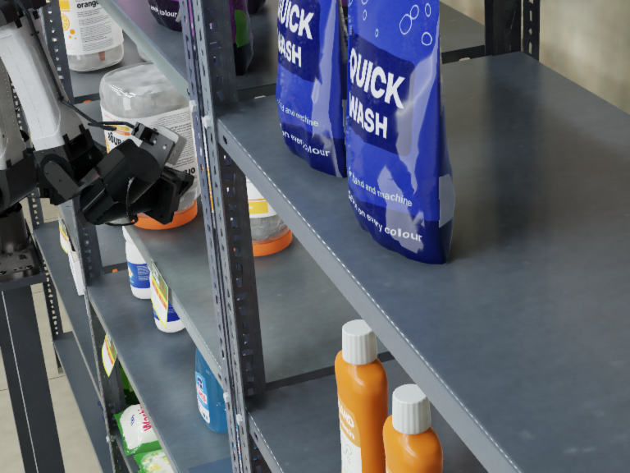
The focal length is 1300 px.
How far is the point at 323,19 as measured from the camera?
3.813 feet

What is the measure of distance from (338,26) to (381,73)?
147 mm

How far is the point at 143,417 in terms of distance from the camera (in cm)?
278.6

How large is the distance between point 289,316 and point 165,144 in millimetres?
317

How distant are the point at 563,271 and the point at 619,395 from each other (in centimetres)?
17.9

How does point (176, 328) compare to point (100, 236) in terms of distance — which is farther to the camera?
point (100, 236)

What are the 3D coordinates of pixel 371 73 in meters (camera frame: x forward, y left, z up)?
(1.040, -0.045, 0.130)

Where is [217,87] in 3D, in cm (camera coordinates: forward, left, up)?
(141.2, 10.5, 16.2)

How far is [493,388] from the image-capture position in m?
0.886

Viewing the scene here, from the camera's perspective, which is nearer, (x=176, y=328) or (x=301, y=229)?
(x=301, y=229)

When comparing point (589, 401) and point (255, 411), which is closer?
point (589, 401)

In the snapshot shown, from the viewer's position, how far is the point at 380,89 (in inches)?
40.48

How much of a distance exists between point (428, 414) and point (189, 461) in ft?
3.344

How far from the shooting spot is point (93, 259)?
2723 millimetres

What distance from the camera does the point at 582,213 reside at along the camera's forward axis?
3.674 feet

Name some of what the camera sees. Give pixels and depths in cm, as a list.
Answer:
- price tag [162, 287]: 187.5 cm
- pouch [390, 139]: 102.9 cm

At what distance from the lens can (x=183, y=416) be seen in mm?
2244

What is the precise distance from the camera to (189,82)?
57.30 inches
